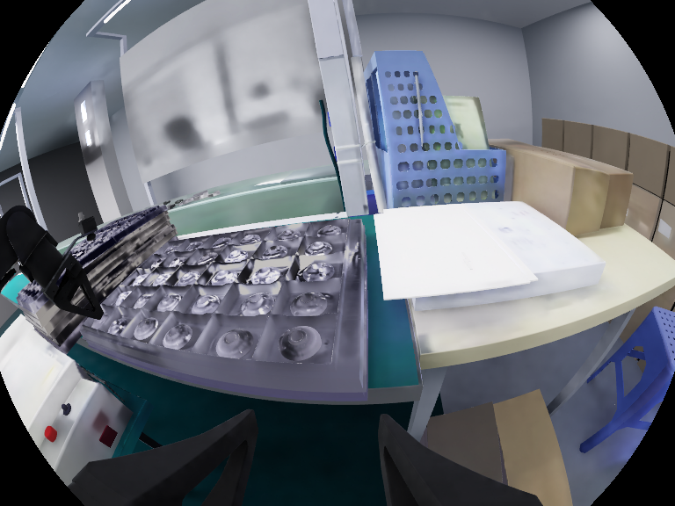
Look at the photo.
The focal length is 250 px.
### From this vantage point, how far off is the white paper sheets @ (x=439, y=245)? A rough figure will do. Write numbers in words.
Twenty-eight centimetres.

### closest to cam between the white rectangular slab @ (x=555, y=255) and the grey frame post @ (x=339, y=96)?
The white rectangular slab.

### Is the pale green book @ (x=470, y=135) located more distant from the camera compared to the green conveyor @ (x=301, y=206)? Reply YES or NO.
NO.

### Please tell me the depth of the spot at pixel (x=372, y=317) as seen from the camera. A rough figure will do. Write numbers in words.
Twenty-five centimetres.

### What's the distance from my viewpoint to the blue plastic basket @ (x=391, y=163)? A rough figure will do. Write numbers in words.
Forty-one centimetres.

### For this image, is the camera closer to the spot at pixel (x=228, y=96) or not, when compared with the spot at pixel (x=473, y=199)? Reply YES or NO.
NO.

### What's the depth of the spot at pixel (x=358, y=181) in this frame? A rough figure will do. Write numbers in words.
Forty-eight centimetres.

